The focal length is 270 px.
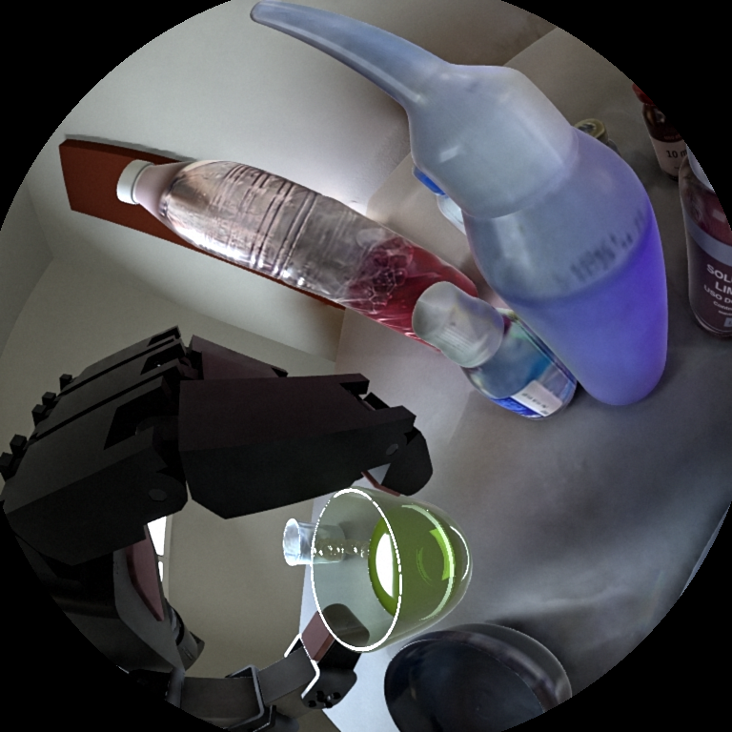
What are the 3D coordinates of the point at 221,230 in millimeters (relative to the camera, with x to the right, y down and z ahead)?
(-73, -69, 111)

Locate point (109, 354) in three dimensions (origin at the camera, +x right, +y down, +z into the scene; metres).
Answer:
(-1.504, -0.070, 1.062)

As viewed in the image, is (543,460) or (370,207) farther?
(370,207)

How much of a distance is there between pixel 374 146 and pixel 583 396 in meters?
0.829

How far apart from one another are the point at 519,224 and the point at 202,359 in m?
0.095

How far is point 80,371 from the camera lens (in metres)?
0.921

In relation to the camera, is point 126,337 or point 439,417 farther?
point 126,337

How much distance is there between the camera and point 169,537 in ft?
3.097

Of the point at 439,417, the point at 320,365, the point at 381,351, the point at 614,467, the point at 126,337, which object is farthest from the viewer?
the point at 320,365

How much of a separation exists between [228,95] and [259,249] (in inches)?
33.19

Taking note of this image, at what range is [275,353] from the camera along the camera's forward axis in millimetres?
1700

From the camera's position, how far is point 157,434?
3.8cm

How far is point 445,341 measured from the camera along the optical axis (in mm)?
78

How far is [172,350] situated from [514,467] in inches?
6.16

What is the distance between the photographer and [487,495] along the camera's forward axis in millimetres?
121

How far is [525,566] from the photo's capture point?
3.34 inches

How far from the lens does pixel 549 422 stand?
0.106 metres

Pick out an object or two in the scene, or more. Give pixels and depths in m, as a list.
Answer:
- clear glass cup [366, 576]: 0.103 m
- clear bottle [242, 202]: 0.106 m
- purple liquid bottle [552, 278]: 0.036 m
